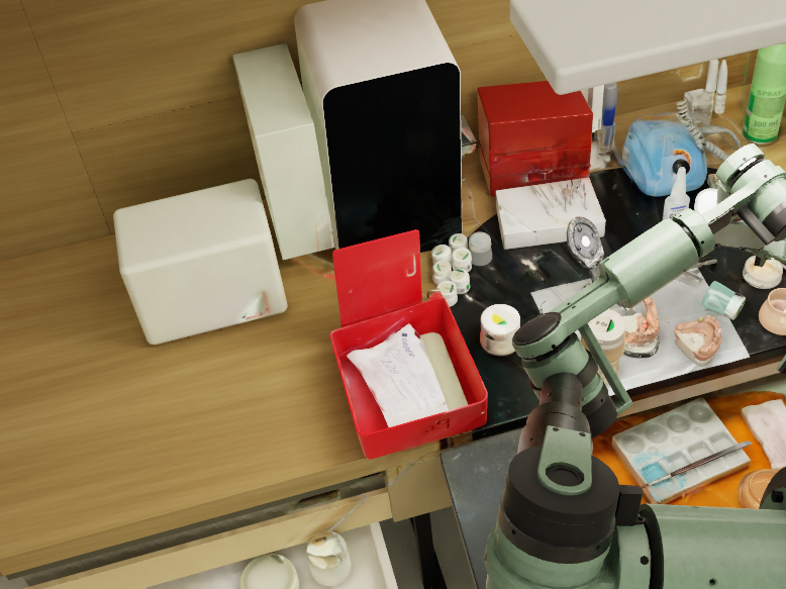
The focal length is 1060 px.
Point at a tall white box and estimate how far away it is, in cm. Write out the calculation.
Pixel: (265, 96)
Opposite edges: (263, 48), (311, 253)
Size in the image = √((311 − 263)² + (253 − 48)²) = 211 px
Actual size ≈ 32.1 cm
Depth = focal length × actual size ÷ size in the image = 1060 × 32.1 ÷ 211 = 161.3 cm
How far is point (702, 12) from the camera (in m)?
1.04
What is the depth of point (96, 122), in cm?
164.4
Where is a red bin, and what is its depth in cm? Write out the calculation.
Pixel: (373, 274)
Opposite edges: (372, 240), (430, 442)
Size in the image = √((430 − 372)² + (442 − 240)²) = 210 px
Actual size ≈ 28.7 cm
Depth = focal length × actual size ÷ size in the image = 1060 × 28.7 ÷ 210 = 144.9 cm
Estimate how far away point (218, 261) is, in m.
1.54
